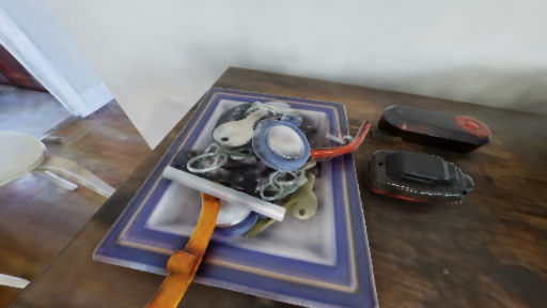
[request] To grasp the black rounded block @ column 406, row 123, what opening width is needed? Report lengths in cm.
[reply] Around 3.6 centimetres.
[request] Which of the black rounded block @ column 406, row 123 and the stool is the camera farther from?
[reply] The stool.
[request] In this picture, how far from the camera is the blue key tag? Report lengths in cm.
[reply] Around 10.8 centimetres.
